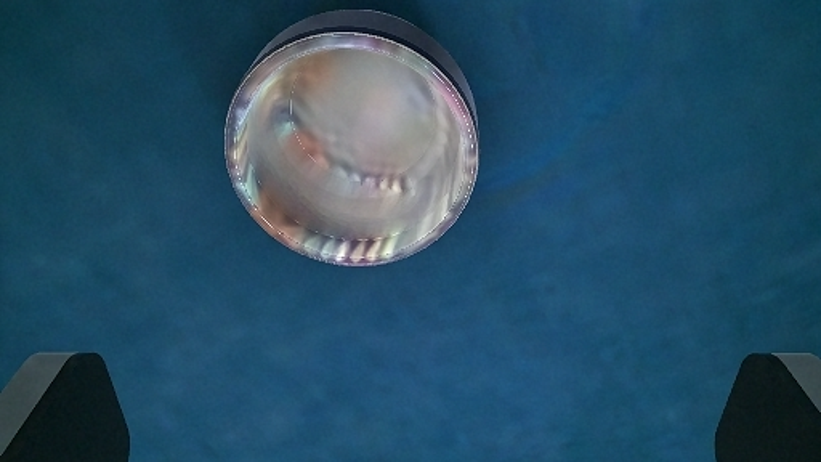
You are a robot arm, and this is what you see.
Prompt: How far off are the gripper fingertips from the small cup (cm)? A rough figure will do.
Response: Around 10 centimetres

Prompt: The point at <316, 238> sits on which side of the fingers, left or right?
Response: Left

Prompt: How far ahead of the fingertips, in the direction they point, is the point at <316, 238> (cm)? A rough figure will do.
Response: Around 7 centimetres

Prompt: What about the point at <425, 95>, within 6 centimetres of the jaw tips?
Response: No

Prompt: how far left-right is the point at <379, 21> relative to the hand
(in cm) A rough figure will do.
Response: 1 centimetre to the left

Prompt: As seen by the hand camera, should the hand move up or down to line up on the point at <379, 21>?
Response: Up

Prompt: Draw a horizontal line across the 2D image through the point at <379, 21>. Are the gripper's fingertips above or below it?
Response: Below

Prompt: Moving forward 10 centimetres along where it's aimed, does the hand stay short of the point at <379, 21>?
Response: No

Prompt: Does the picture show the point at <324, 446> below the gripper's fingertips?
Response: Yes

